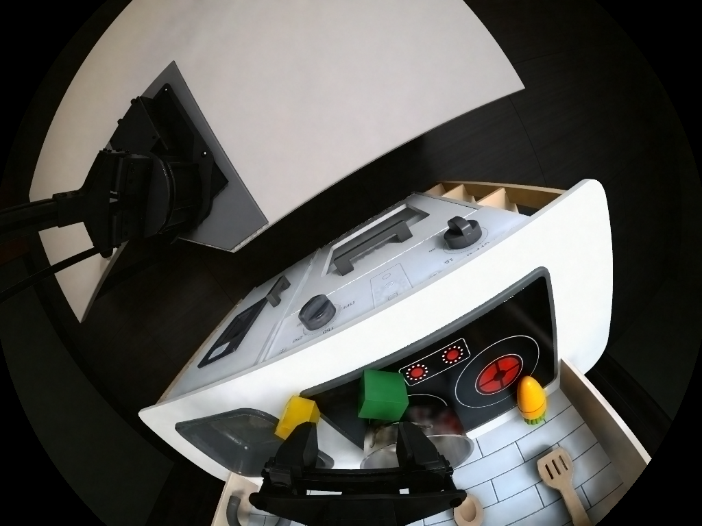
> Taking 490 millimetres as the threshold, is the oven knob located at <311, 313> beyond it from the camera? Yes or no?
no
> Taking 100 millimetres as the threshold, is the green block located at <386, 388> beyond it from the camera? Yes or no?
yes
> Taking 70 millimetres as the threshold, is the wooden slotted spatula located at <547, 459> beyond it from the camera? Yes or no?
yes
